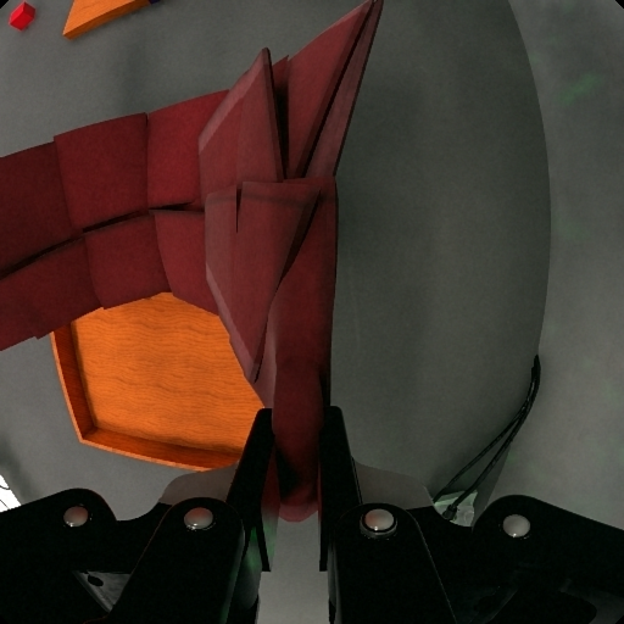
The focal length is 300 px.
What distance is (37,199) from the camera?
149mm

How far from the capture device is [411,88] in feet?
0.823

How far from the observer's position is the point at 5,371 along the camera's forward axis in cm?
32.8

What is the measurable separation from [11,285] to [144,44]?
318 millimetres

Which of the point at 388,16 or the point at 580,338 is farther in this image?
the point at 580,338

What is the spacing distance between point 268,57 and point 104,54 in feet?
1.175

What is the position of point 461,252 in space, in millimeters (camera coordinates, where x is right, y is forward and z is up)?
(165, 299, 65)

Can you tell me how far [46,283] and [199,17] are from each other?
1.122 ft

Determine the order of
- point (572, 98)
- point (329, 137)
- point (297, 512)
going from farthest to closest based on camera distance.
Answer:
point (572, 98), point (329, 137), point (297, 512)

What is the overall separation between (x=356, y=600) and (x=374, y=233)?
0.983ft

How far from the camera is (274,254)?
9.1 centimetres

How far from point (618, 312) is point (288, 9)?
50.2cm

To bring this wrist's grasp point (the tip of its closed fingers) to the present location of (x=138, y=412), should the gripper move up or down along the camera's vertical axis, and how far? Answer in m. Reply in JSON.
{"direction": "down", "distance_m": 0.099}

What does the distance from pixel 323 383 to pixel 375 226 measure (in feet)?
0.821

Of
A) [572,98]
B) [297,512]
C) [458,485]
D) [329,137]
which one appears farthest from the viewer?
[458,485]

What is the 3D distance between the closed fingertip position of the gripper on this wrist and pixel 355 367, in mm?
259

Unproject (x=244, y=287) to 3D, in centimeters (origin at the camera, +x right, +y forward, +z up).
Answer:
(-2.7, 11.5, 1.0)

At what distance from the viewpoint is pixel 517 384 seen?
34.7 centimetres

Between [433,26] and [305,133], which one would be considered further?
[433,26]

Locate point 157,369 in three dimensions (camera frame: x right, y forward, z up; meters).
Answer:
(-0.185, 0.322, -0.069)

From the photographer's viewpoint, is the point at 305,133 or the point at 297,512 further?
the point at 305,133

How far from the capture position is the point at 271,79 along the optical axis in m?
0.097

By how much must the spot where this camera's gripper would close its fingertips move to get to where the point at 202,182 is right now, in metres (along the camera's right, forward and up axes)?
(-0.071, 0.103, 0.123)

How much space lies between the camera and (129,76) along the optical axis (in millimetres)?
233

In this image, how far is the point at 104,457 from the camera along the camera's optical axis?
36.8 centimetres

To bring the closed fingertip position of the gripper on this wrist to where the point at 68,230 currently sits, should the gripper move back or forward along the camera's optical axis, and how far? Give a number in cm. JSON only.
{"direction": "forward", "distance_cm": 9.9}

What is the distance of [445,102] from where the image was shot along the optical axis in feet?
0.835
